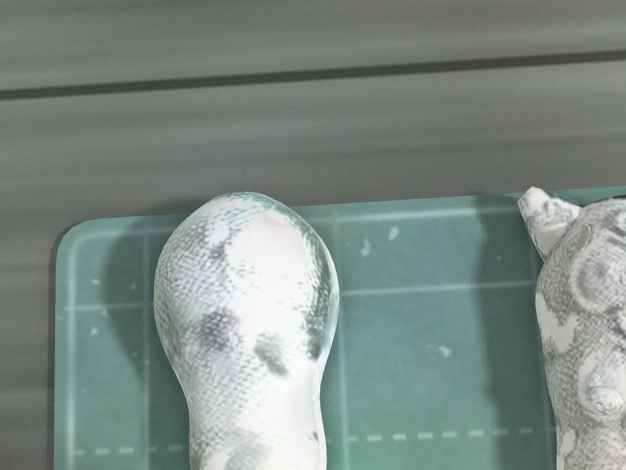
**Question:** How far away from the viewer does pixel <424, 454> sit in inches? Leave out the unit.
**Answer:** 13.8

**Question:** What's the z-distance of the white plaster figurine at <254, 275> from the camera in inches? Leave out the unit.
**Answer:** 13.1

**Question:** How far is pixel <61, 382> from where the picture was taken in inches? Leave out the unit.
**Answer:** 14.3

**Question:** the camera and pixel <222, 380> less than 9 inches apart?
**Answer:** No

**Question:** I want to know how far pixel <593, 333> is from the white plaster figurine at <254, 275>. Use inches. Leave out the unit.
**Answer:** 3.1

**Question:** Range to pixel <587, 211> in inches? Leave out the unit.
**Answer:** 13.6

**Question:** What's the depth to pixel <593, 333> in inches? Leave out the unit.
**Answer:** 12.9

